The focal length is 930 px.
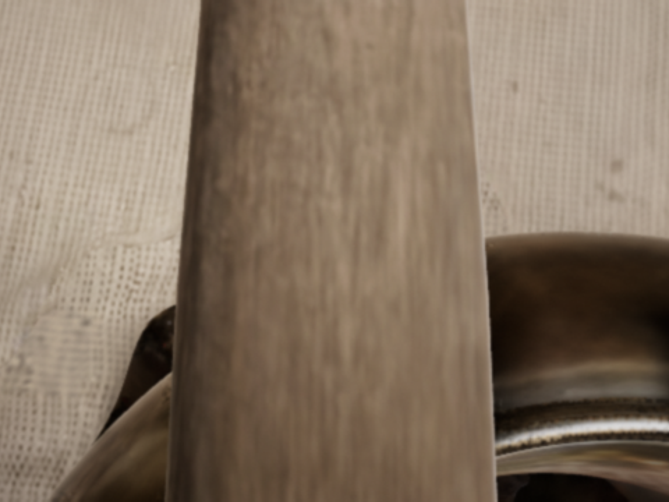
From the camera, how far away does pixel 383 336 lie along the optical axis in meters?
0.090

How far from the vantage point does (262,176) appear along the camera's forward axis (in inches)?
3.62

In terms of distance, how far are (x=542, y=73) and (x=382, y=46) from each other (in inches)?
16.59

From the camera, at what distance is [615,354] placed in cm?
11.6

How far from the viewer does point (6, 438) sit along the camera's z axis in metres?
0.459

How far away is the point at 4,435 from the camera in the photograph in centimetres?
46.0

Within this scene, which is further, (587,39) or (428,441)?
(587,39)

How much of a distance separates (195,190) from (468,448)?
37 mm

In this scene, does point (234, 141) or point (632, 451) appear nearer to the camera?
point (234, 141)

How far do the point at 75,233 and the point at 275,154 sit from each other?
0.411 meters

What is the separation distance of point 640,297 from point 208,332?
0.062 meters

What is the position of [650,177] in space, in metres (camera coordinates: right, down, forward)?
(0.164, -0.038, 0.484)

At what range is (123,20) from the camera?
511mm

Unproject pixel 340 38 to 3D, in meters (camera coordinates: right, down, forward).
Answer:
(0.001, -0.022, 0.097)

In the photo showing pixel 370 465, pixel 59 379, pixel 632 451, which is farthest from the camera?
pixel 59 379

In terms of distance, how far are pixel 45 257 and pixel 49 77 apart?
0.100 meters

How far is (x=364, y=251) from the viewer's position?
9.2 centimetres

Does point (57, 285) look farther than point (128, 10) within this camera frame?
No

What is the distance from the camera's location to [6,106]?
0.501 meters

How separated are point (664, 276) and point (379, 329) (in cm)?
5.4

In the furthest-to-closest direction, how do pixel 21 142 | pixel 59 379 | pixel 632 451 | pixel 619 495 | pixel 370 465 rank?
pixel 21 142
pixel 59 379
pixel 619 495
pixel 632 451
pixel 370 465

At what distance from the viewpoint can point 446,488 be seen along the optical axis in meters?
0.087

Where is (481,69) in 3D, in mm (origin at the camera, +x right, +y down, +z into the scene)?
(79, -98, 500)
